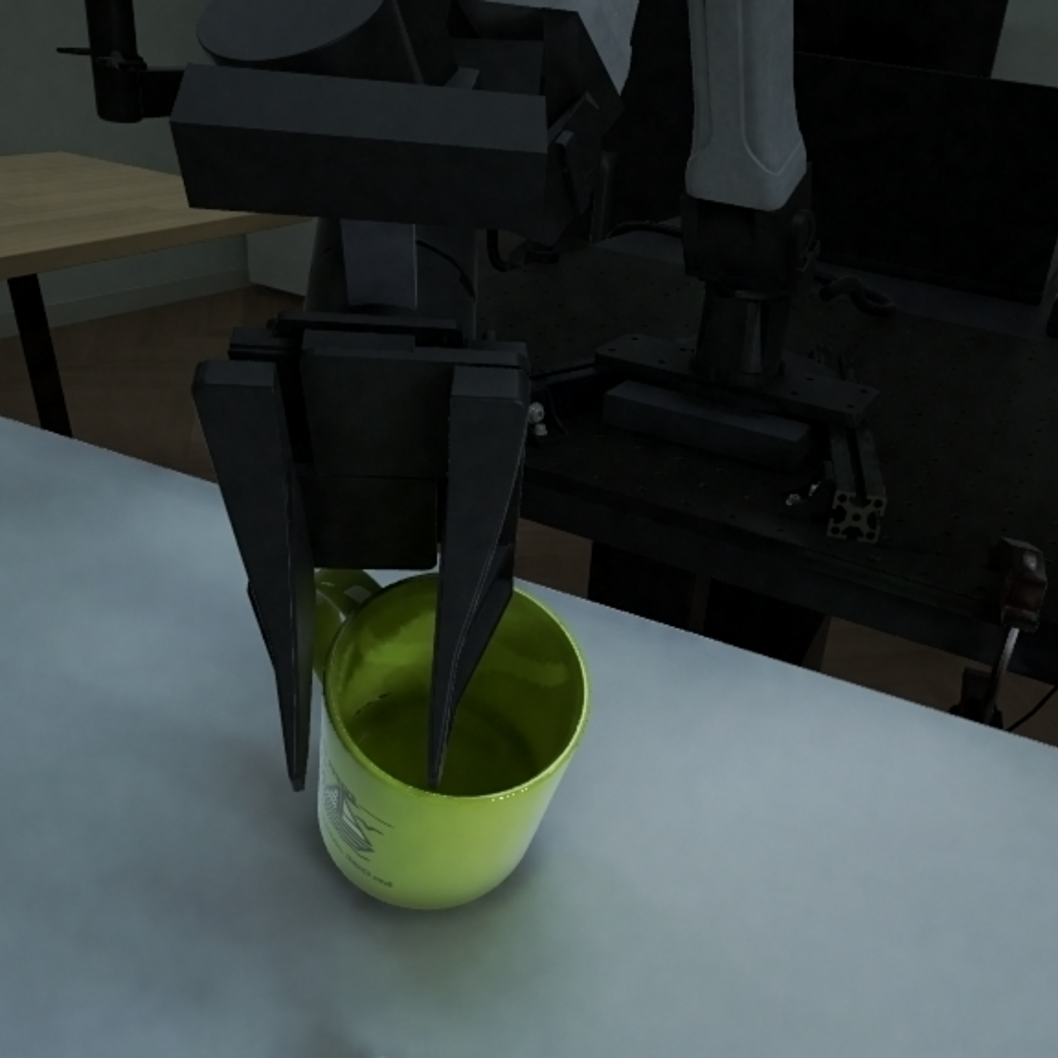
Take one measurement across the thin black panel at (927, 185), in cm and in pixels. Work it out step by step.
True span ≈ 24.6 cm
Endpoints: (914, 280), (944, 71)
Span in the image = √((944 - 914)² + (280 - 71)²) = 211 px
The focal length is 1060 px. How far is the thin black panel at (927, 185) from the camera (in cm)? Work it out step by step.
Distance from the camera = focal length · true span / span in the image = 1060 · 24.6 / 211 = 123.6 cm
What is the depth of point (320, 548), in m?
0.349
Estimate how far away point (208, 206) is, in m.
0.273
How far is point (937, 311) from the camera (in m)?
1.208
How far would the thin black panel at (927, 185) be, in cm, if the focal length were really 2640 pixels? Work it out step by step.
Distance from the camera = focal length · true span / span in the image = 2640 · 24.6 / 211 = 307.8 cm
